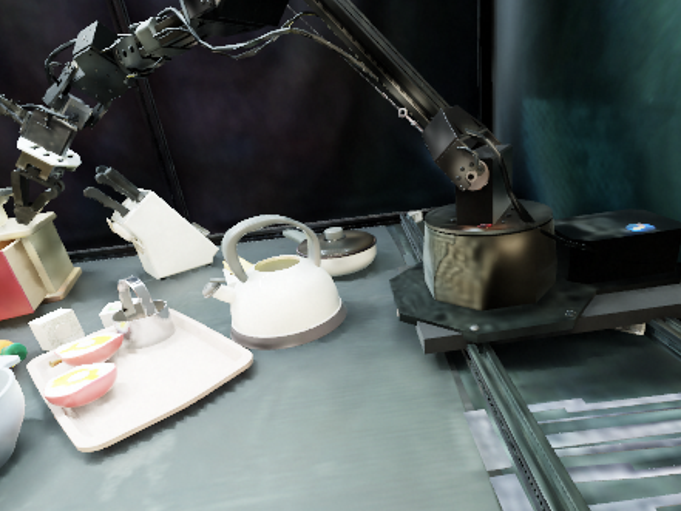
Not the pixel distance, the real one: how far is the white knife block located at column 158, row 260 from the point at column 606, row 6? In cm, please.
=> 68.5
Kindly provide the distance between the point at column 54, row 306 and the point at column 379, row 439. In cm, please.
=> 57.7
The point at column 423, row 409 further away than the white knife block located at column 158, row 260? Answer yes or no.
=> No.
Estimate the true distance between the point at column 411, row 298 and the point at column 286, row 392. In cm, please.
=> 15.5
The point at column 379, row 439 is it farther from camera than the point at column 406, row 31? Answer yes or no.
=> No.
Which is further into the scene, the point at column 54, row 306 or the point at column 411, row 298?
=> point at column 54, row 306
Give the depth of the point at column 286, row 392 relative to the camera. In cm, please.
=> 35.0
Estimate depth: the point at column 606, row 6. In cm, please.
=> 46.4
